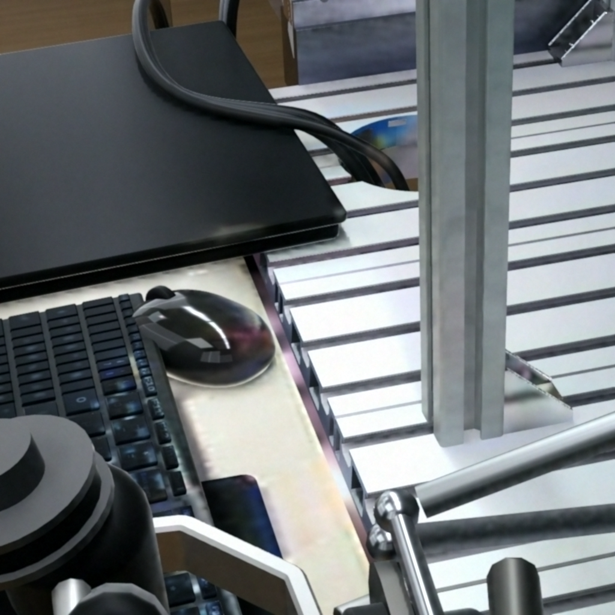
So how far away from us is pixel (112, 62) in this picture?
38.3 inches
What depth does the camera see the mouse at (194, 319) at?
27.2 inches
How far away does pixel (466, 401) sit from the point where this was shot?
25.6 inches
